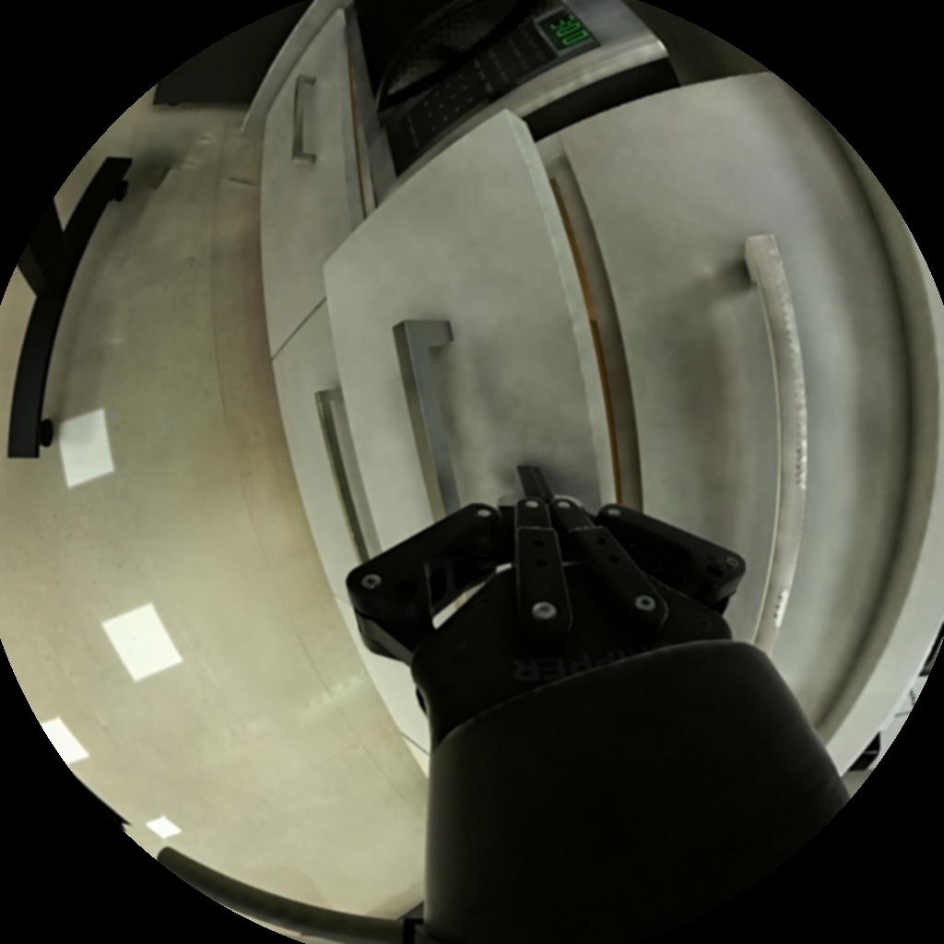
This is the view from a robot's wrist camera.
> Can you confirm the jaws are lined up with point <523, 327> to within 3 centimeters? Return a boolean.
false
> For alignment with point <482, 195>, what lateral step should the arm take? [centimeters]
left: 2.1 centimeters
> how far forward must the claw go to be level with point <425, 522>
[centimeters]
around 5.9 centimeters
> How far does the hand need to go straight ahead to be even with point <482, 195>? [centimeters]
around 3.2 centimeters
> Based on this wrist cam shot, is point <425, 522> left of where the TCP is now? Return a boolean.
true
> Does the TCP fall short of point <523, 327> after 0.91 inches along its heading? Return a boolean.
false
